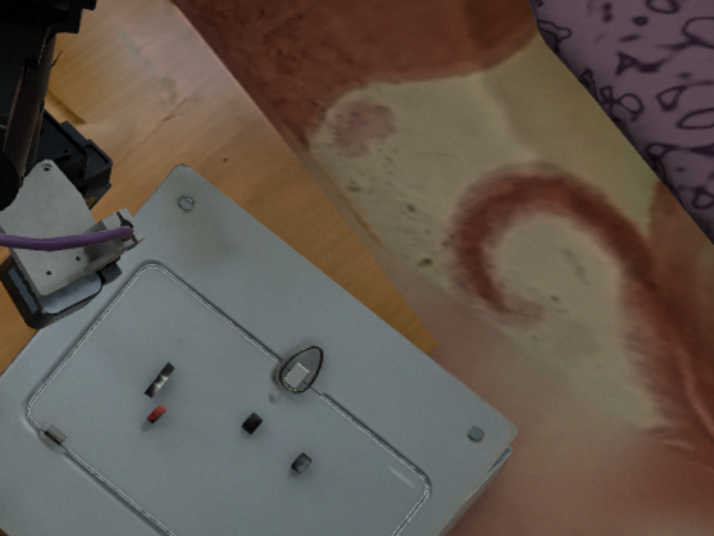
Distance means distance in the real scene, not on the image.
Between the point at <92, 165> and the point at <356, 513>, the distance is 1.0 ft.
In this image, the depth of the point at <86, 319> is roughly 6.2 ft.
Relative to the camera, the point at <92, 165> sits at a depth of 5.7 ft.
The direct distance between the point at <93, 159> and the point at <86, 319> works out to 0.6 ft.
